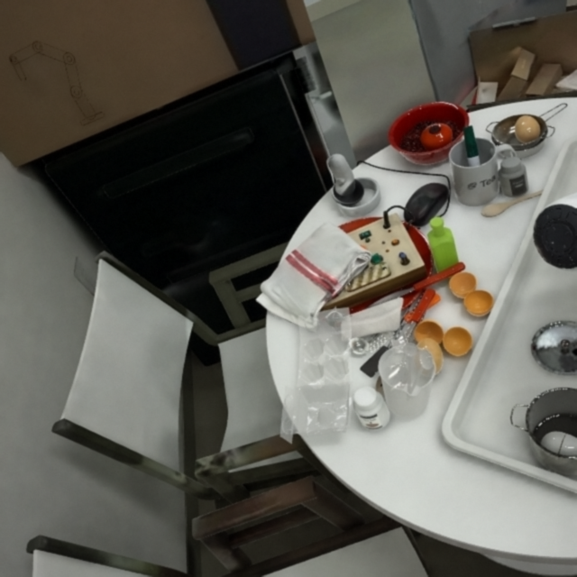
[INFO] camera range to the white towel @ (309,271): 41.8 inches.
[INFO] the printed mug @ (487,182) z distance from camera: 42.1 inches.
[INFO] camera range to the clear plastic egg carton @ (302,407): 36.8 inches.
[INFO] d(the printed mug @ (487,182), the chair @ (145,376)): 32.2 inches.
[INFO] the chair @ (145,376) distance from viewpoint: 52.1 inches.
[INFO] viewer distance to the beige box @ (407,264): 39.9 inches.
